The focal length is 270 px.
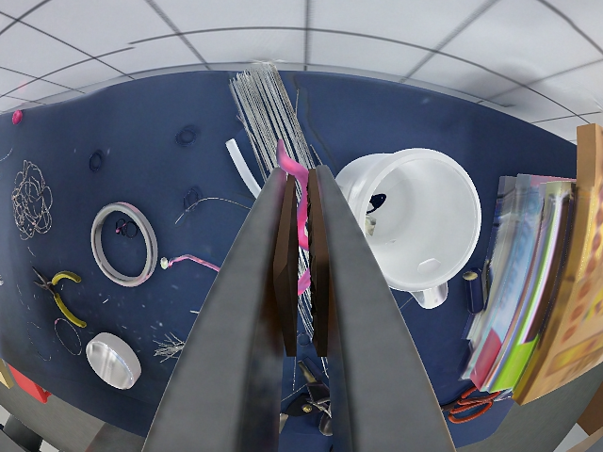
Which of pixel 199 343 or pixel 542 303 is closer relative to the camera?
pixel 199 343

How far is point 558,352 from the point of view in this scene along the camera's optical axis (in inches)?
6.11

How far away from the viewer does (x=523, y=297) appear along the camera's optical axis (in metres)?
0.189

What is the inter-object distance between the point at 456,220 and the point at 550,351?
18.5 centimetres

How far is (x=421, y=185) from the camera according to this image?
0.198m

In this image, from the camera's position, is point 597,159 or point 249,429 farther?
point 597,159

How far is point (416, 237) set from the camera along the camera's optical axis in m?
0.197

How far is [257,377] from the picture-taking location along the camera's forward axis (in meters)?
0.026

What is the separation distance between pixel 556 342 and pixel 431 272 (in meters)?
0.181

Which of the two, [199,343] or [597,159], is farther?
[597,159]

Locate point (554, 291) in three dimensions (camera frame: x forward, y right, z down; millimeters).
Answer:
(164, 234, 61)

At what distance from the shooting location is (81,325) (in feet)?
0.848

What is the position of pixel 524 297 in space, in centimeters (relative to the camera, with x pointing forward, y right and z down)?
(18.8, 21.3, 6.8)

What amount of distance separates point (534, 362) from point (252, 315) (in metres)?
0.302

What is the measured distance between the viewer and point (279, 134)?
22.5 cm

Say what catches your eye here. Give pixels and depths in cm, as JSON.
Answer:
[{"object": "white ring", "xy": [115, 275], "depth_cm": 24.4}, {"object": "small dark cylinder", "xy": [475, 304], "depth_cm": 24.4}]

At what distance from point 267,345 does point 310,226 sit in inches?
1.01

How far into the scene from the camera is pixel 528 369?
0.175 m
